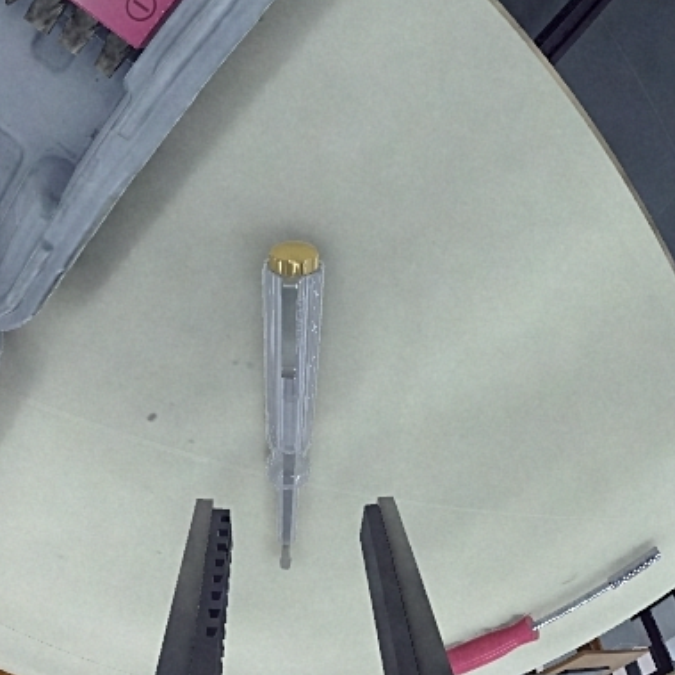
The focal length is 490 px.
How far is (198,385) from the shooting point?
127 millimetres

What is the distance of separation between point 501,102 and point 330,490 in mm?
125

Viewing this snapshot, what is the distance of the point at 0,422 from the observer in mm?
130

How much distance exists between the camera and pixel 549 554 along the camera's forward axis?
217 millimetres

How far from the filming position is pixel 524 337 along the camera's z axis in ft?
0.432

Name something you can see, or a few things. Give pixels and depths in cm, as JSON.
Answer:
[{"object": "pink screwdriver", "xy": [462, 652], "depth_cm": 26.9}, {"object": "clear test screwdriver", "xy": [285, 346], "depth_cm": 10.6}]

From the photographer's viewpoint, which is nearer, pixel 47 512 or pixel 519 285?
pixel 519 285

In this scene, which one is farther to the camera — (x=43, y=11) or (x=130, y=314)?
(x=130, y=314)

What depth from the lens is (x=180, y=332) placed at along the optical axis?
117 millimetres

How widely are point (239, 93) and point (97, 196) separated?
0.116 feet

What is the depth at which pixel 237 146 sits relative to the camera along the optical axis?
93 mm

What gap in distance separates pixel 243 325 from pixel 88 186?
0.176 ft

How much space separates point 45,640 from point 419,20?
0.380 metres

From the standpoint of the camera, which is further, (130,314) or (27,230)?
(130,314)

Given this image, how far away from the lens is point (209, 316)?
115 mm

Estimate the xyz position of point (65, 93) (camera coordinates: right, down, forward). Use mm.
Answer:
(-53, -46, 76)

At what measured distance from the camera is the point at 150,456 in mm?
142

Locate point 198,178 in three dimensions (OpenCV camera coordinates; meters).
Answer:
(-0.029, -0.033, 0.096)
